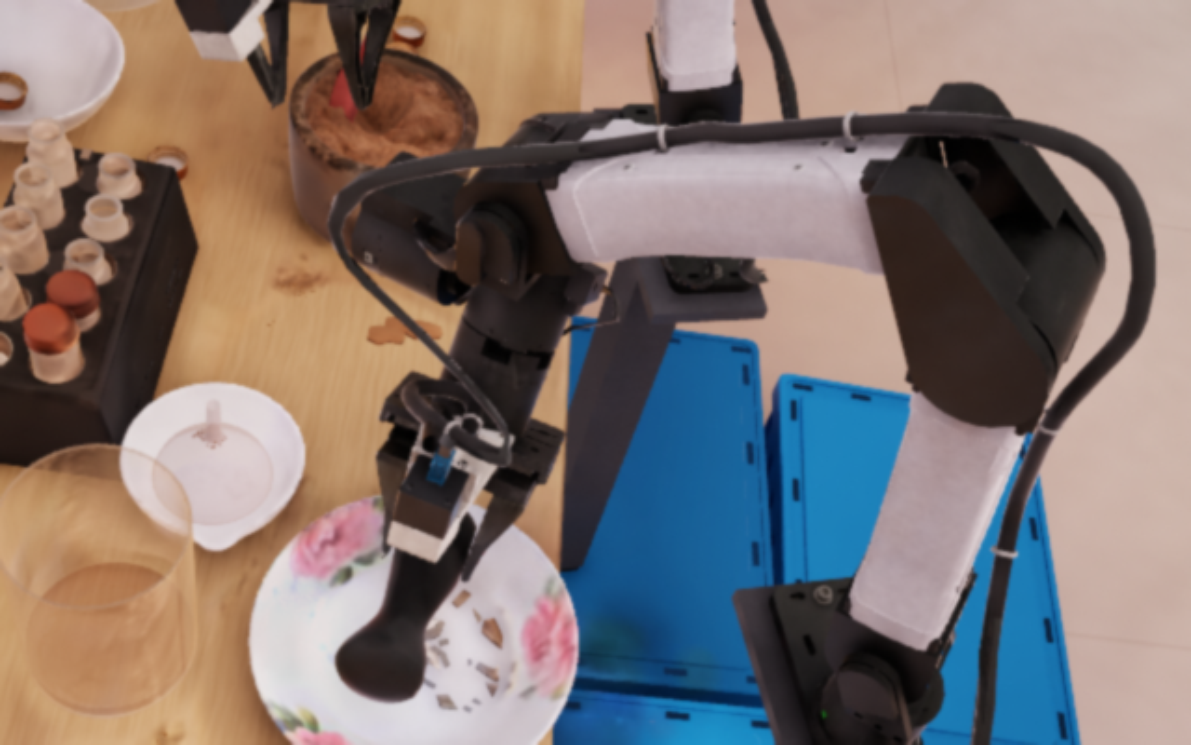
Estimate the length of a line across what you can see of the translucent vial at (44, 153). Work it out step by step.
True size: about 2.9 cm
Endpoints: (28, 158), (72, 147)
Size in pixels = sqrt((72 - 28)^2 + (158 - 147)^2) = 45 px
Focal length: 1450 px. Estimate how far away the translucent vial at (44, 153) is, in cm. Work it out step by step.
Distance = focal length * true size / size in pixels = 1450 * 2.9 / 45 = 93.4 cm
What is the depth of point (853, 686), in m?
0.824
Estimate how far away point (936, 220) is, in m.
0.587
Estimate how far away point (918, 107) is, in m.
0.644
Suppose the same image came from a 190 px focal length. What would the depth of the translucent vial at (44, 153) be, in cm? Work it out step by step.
Distance = focal length * true size / size in pixels = 190 * 2.9 / 45 = 12.2 cm
